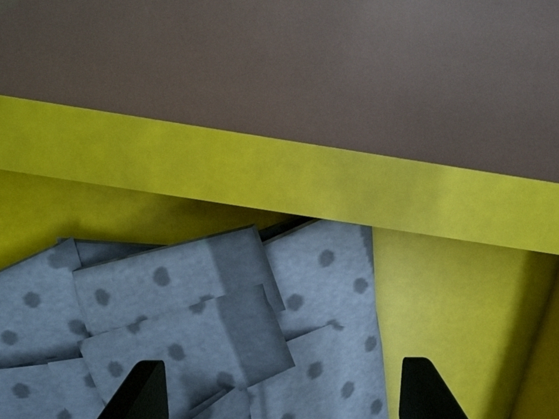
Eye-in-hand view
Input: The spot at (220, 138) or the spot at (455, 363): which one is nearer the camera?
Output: The spot at (220, 138)
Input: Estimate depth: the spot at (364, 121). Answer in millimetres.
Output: Approx. 163 millimeters
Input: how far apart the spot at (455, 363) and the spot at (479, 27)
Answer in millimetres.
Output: Approx. 175 millimeters
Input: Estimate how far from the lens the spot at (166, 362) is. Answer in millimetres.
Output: Approx. 153 millimeters
